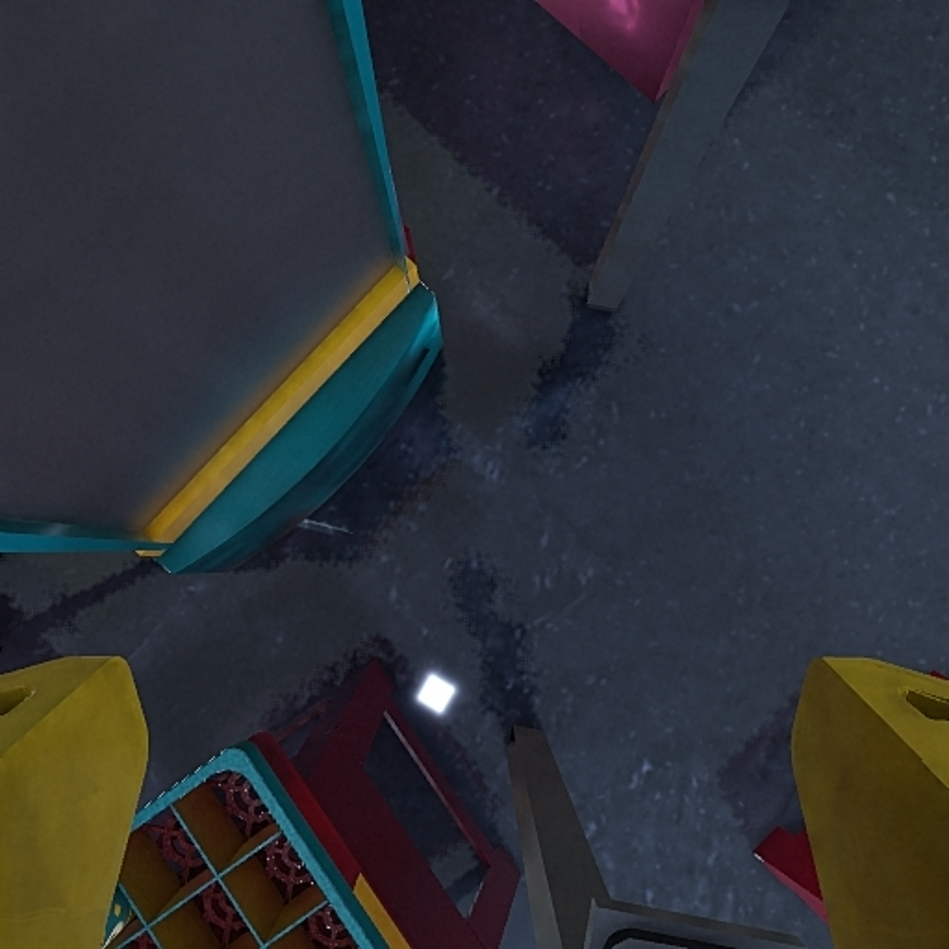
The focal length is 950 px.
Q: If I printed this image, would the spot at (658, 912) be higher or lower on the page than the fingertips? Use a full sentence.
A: The spot at (658, 912) is lower in the image.
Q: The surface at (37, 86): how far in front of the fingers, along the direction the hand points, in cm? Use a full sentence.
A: Along the tool axis, the surface at (37, 86) sits beyond the tool tip by 36.5 centimeters.
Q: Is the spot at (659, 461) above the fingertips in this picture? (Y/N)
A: Y.
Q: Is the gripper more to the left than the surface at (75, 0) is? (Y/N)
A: N
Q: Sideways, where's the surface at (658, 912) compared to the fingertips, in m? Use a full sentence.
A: Seen from the wrist camera, the surface at (658, 912) is offset from the fingertips by 0.069 meters right.
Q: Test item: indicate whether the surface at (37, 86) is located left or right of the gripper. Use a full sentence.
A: The lateral correction needed for the surface at (37, 86) is to the left.
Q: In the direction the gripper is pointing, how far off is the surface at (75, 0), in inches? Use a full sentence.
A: Depth-wise, along the approach, the surface at (75, 0) lies in front of the fingers by 14.4 inches.
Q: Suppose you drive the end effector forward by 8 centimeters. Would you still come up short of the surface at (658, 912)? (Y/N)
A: Y
